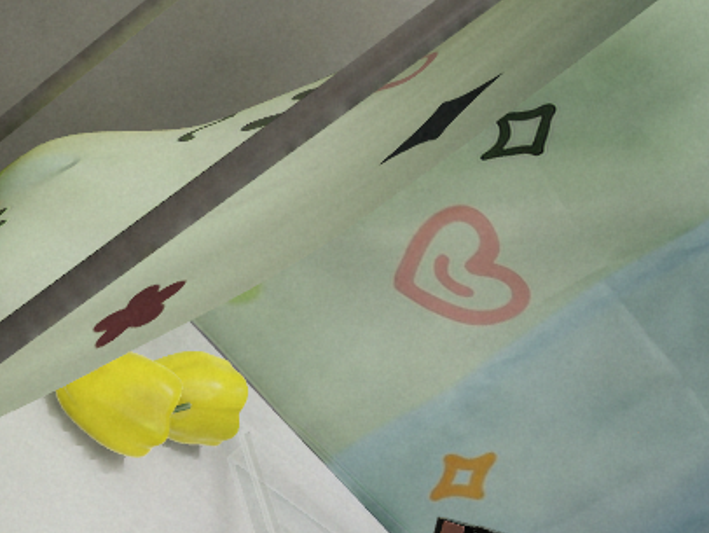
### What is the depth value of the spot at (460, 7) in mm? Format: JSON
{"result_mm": 619}

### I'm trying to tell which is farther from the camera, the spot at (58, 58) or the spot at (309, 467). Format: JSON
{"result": "spot at (58, 58)"}

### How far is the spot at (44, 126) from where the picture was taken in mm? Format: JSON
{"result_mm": 1885}

